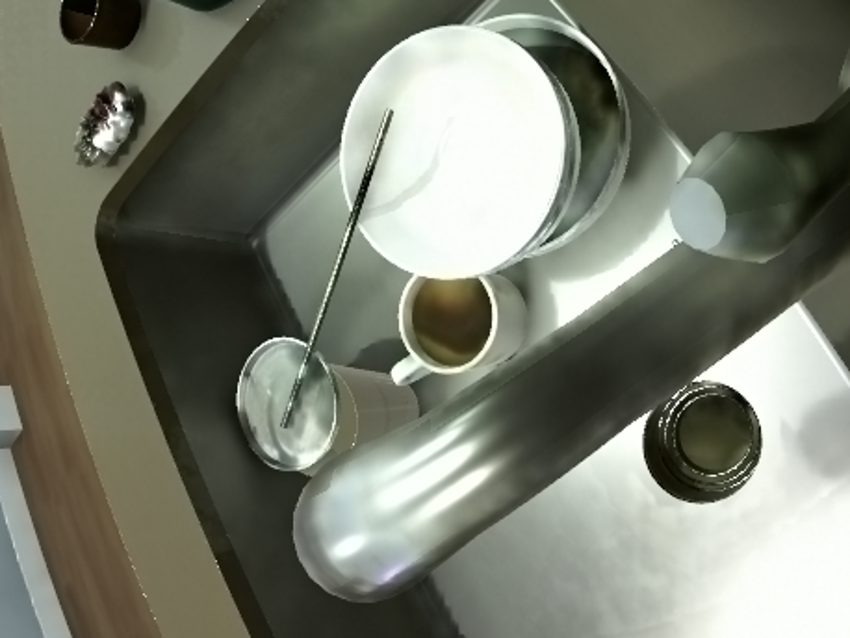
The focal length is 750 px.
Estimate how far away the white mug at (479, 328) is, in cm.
55.8
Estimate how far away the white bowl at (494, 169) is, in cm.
47.8
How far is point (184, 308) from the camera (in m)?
0.624
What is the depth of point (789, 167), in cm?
9.7
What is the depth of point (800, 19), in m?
0.287
